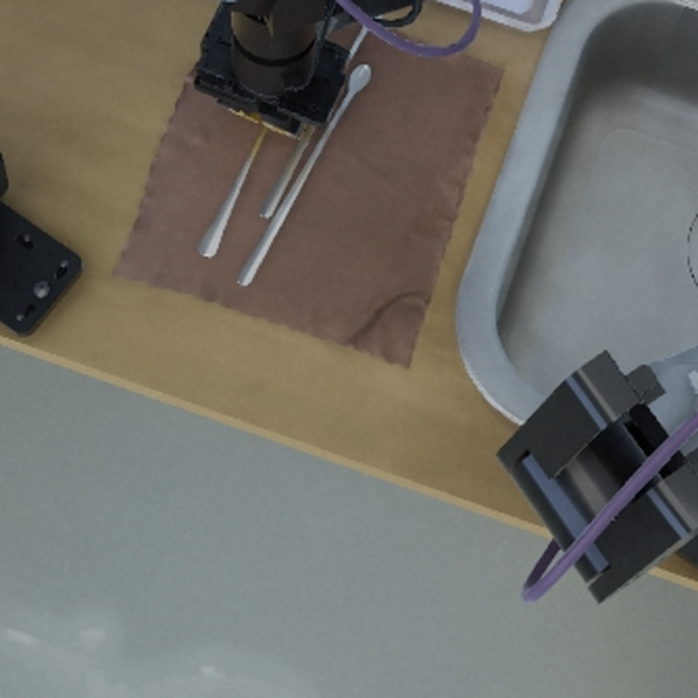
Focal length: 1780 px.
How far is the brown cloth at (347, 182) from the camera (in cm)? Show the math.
Physical span ≈ 22.5 cm
Edge pixels: (166, 125), (458, 218)
Span in the image = √((458 - 166)² + (218 - 125)²) = 306 px
Depth = focal length · physical span / span in the image = 1780 · 22.5 / 306 = 130.9 cm
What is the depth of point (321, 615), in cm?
207.1
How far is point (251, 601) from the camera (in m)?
2.068
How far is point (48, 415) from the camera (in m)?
2.124
